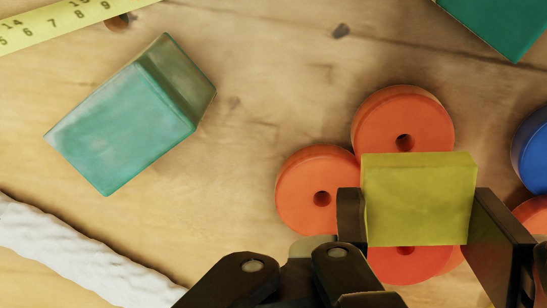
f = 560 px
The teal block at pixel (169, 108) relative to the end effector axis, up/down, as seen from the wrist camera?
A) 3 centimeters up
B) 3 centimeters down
A
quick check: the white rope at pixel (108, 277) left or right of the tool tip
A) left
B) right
A
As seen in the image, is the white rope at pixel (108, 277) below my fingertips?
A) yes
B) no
A
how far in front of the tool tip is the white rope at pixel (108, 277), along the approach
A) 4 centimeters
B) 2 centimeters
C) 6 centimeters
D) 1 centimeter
A
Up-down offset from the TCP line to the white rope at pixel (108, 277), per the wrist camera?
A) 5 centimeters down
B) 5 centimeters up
A
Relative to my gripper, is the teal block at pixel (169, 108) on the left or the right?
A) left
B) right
A
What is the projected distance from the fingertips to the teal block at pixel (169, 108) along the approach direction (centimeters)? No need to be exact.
1 centimeter.
